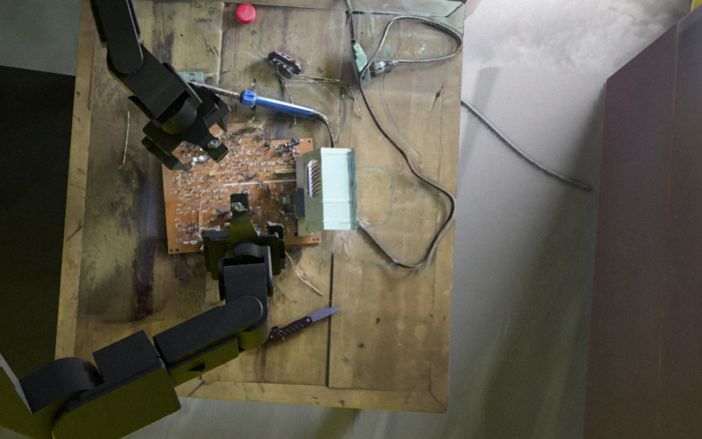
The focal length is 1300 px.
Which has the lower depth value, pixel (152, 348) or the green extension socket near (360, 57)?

pixel (152, 348)

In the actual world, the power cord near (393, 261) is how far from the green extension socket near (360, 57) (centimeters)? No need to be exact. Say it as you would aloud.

thirty-three centimetres

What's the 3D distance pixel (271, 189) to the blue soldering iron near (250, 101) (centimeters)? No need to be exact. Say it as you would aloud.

fourteen centimetres

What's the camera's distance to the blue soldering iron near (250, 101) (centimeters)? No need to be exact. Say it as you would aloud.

two hundred four centimetres

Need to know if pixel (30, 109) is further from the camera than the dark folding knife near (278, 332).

yes

